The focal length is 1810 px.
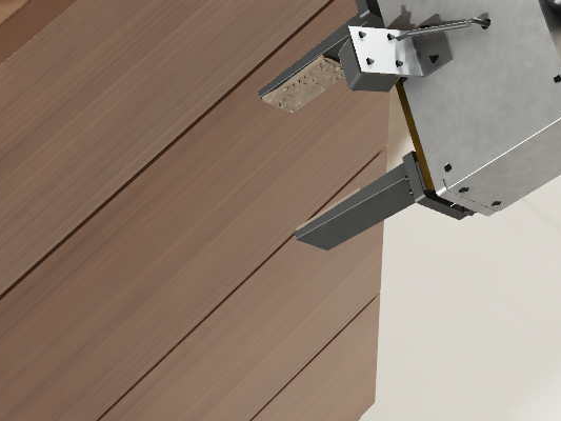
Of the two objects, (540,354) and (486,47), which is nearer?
(486,47)

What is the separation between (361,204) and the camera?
2.959 ft

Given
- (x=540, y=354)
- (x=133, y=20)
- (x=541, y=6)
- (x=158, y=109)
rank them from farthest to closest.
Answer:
1. (x=540, y=354)
2. (x=158, y=109)
3. (x=133, y=20)
4. (x=541, y=6)

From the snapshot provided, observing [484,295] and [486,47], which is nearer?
[486,47]

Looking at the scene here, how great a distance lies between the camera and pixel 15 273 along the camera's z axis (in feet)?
3.27

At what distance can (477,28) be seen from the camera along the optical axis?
866 mm

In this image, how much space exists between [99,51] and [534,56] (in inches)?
8.75

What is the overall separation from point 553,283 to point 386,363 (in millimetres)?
197

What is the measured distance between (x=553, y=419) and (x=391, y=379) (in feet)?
0.55

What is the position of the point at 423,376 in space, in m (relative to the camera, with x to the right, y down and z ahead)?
(0.146, 0.169, 1.843)

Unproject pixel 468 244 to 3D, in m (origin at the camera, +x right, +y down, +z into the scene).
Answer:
(0.199, 0.036, 1.914)

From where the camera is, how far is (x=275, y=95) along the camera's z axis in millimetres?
963

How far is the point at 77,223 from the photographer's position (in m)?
1.02

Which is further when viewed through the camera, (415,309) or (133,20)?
(415,309)

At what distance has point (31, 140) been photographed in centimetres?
91.9

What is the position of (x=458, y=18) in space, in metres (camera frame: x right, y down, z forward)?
(0.086, -0.093, 0.876)

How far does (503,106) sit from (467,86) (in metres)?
0.03

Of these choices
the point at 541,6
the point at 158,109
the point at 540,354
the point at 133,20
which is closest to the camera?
the point at 541,6

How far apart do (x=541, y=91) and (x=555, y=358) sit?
1.05 metres

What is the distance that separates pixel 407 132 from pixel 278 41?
92.3 centimetres

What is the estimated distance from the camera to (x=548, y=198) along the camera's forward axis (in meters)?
1.94

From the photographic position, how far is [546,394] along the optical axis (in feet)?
6.00

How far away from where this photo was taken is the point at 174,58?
0.98 meters
